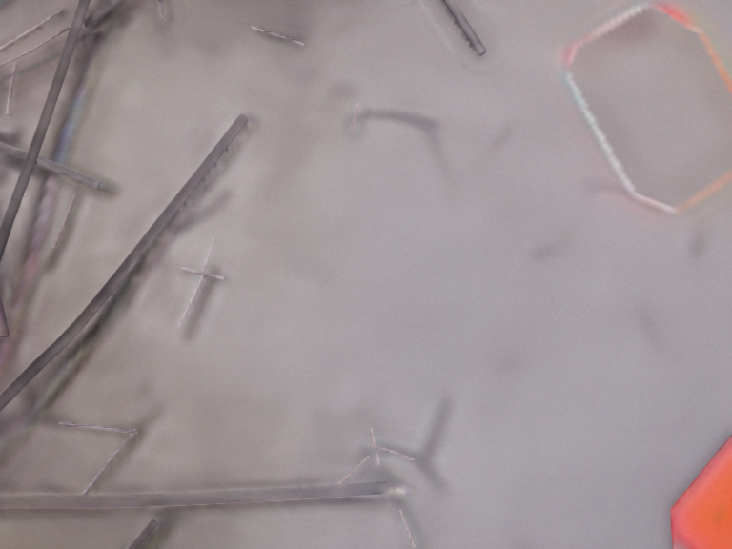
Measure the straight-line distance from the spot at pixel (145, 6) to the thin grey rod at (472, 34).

117 mm

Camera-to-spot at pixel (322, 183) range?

257 mm

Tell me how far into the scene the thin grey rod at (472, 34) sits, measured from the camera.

269 mm

